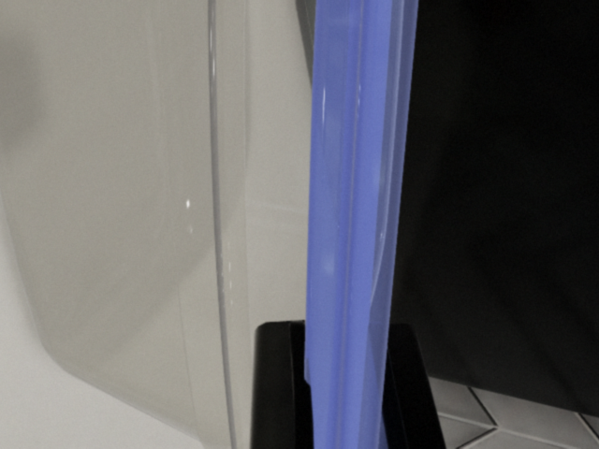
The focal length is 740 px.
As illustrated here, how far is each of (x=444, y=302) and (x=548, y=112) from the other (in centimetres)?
17.8

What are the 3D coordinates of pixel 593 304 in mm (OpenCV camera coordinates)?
(159, 43, 406)

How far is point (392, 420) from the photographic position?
0.08 metres

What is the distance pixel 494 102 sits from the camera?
31.3 centimetres

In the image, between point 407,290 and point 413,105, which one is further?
point 407,290

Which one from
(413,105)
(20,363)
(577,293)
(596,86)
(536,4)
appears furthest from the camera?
(577,293)

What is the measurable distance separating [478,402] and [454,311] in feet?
0.52

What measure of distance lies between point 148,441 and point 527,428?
1.307ft

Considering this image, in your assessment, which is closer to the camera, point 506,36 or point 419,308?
point 506,36

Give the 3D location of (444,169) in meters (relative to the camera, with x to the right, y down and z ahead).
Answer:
(0.069, -0.026, 0.359)

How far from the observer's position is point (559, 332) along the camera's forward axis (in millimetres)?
441

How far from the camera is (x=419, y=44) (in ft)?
0.99

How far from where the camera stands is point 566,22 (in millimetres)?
272

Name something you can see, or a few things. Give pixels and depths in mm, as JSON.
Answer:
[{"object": "blue lid", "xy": [355, 185], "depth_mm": 69}]

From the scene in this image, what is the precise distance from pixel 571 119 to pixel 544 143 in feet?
0.06

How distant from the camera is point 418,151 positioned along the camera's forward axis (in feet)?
1.16

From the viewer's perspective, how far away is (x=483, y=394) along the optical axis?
23.35 inches

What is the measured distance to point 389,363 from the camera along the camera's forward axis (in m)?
0.09
